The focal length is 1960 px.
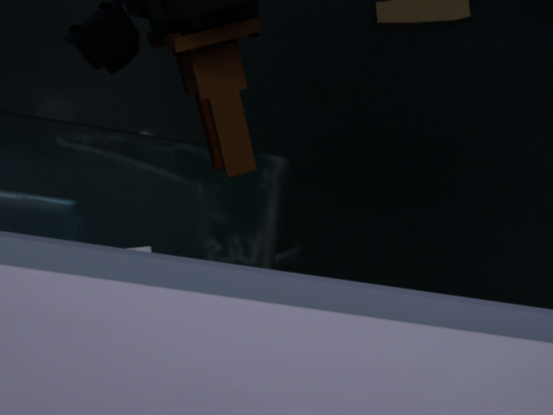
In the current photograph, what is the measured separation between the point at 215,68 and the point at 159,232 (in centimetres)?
15.7

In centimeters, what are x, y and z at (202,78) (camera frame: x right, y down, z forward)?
(-3.1, -5.5, 82.8)

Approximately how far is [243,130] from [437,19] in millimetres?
206

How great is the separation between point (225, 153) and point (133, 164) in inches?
5.72

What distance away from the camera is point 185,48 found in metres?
0.805

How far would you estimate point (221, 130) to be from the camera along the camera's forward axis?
32.83 inches

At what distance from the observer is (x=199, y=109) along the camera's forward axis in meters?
0.869

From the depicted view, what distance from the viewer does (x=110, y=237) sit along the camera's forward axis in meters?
0.963

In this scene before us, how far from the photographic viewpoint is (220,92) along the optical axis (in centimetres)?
83.1

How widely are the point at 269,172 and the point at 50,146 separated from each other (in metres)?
0.109

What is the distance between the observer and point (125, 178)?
38.23 inches

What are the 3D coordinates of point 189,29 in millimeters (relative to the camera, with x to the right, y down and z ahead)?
(-38, -78, 861)

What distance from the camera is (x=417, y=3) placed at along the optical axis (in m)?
1.008

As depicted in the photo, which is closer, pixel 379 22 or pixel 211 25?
pixel 211 25

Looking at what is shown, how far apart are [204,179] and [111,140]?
0.166 feet

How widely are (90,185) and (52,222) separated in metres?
0.026

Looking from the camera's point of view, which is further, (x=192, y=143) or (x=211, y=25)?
(x=192, y=143)

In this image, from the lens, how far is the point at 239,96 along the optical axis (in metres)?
0.833

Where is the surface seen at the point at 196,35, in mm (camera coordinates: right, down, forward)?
(-33, -70, 805)

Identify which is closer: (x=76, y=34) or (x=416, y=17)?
(x=76, y=34)

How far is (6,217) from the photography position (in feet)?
3.162
